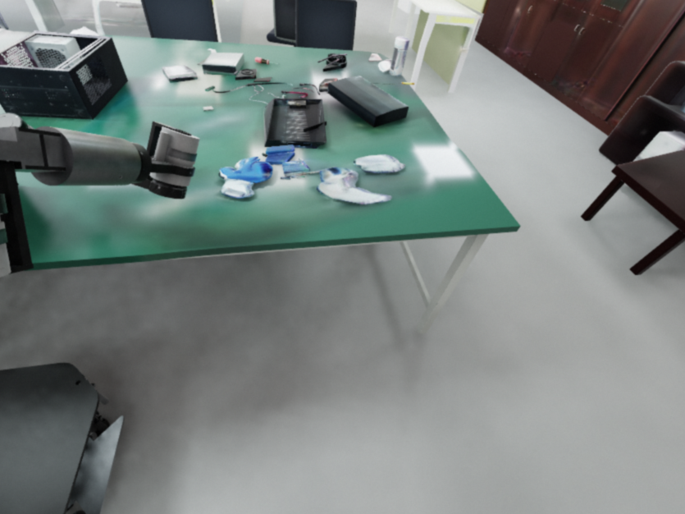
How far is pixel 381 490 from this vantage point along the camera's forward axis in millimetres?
1175

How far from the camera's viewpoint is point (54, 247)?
0.772 m

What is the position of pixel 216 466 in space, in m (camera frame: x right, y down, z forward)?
(-0.436, 0.721, 1.169)

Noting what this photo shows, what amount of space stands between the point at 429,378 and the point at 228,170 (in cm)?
117.5

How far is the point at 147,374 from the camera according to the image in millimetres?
1330

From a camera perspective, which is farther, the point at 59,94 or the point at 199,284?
the point at 199,284

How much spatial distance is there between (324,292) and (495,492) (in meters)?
1.019

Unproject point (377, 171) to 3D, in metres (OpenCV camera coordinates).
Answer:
(0.124, -0.298, 1.079)

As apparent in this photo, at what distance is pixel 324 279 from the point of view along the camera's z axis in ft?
5.597

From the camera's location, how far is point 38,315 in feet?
4.710

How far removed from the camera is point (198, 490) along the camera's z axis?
1125 millimetres

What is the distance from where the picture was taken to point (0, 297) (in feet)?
4.820

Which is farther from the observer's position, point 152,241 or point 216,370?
point 216,370

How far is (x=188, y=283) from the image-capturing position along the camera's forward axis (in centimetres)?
160.9

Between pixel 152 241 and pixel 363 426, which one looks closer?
pixel 152 241

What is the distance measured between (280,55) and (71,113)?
1.068 metres

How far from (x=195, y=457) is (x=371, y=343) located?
78.8 centimetres
